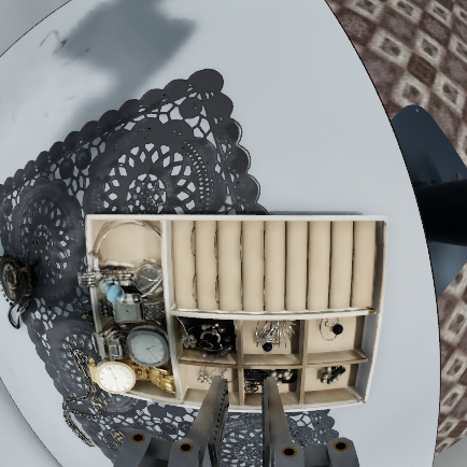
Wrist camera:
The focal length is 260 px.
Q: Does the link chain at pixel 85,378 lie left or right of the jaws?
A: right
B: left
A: B: left
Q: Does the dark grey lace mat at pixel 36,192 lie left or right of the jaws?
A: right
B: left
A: B: left
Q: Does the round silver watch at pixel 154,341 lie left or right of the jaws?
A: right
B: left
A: B: left
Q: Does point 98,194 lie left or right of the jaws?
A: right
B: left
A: B: left
